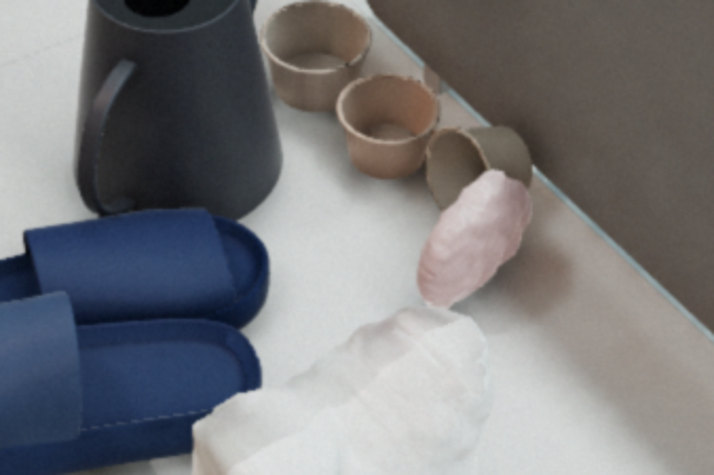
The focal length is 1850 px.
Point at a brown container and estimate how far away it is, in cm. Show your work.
Location: (330, 47)
Endpoints: (315, 0), (315, 111)
Span in pixels = 111 − 0 = 111 px
Actual span ≈ 8.9 cm
Distance = focal length × actual span ÷ span in pixels = 1850 × 8.9 ÷ 111 = 148.3 cm
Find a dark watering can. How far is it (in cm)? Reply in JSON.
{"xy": [134, 140], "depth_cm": 125.7}
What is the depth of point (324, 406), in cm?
103.6
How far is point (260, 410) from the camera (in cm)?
102.9
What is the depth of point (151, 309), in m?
1.195
